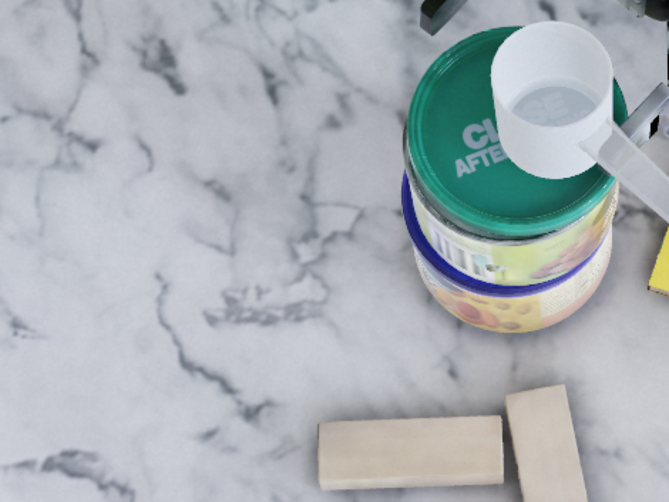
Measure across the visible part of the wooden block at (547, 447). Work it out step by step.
Real size ≈ 2.6 cm
Edge pixels: (513, 454), (576, 442)
Size in pixels = √((576 - 513)² + (454 - 442)²) = 64 px
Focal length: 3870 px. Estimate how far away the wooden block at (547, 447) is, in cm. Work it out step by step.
Depth = focal length × real size / size in pixels = 3870 × 2.6 / 64 = 157.2 cm
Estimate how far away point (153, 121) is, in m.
1.656
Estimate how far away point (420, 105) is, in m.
1.514
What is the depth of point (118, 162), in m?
1.650
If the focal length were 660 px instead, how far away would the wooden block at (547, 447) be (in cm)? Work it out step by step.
Depth = focal length × real size / size in pixels = 660 × 2.6 / 64 = 26.8 cm
